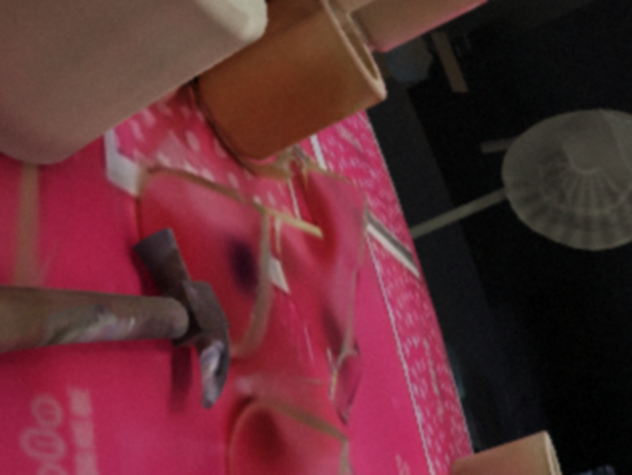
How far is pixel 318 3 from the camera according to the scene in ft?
1.68

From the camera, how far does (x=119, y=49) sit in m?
0.26

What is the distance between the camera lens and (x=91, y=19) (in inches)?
9.75

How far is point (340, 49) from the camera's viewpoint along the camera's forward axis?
1.680 ft

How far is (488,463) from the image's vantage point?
0.78 metres

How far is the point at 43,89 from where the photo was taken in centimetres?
26.7
